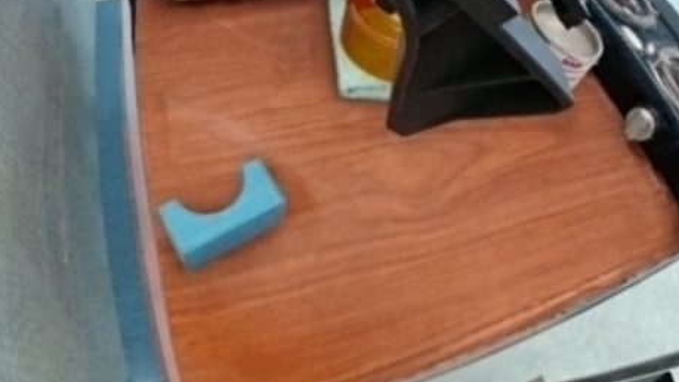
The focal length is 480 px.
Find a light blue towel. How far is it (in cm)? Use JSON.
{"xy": [361, 83], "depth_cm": 32.9}
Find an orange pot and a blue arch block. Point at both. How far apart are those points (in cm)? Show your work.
Orange pot: pixel (380, 52), depth: about 31.1 cm
Blue arch block: pixel (256, 184), depth: about 25.3 cm
Offset across the image: about 11.2 cm
Depth offset = 31.1 - 25.3 = 5.8 cm
Straight-line distance = sqrt(offset across the image^2 + depth offset^2) = sqrt(11.2^2 + 5.8^2) = 12.6 cm
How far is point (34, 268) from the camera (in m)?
0.251
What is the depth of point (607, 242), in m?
0.318
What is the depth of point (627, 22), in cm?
39.7
